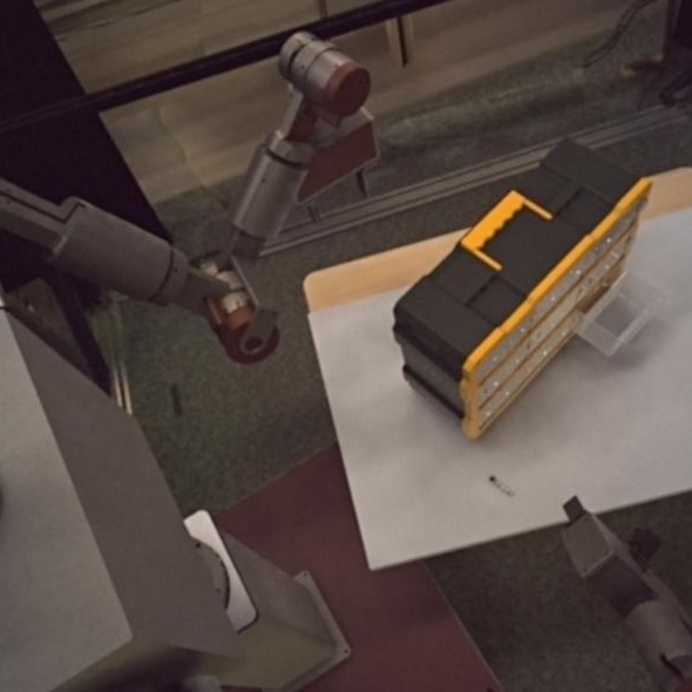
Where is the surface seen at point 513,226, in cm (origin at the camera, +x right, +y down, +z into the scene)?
(24.1, -17.2, 106.5)

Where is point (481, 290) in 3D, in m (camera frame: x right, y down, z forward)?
(0.190, -0.078, 1.038)

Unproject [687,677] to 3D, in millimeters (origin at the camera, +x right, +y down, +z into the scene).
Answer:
(306, 297, 669)

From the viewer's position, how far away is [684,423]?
1215 millimetres

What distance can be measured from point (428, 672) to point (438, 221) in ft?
4.105

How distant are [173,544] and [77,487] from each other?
0.560 ft

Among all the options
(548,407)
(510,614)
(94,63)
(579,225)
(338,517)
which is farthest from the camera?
(94,63)

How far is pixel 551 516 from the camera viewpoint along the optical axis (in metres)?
1.186

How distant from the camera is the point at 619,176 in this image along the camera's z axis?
3.516ft

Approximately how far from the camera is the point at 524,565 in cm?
170.6

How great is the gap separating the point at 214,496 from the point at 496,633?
760 mm

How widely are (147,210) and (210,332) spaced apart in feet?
1.306

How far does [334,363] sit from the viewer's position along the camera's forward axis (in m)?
1.366

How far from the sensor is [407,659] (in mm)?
1369

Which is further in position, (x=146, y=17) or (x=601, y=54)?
(x=601, y=54)

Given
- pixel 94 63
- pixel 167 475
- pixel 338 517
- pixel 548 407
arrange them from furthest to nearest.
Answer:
pixel 94 63 → pixel 167 475 → pixel 338 517 → pixel 548 407

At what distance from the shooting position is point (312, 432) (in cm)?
193.2

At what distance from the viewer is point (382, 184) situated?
2240mm

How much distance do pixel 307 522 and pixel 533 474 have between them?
503 mm

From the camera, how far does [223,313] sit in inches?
37.50

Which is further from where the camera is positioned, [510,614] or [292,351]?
[292,351]

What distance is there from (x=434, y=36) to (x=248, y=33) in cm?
67.0

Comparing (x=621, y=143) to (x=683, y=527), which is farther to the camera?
(x=621, y=143)
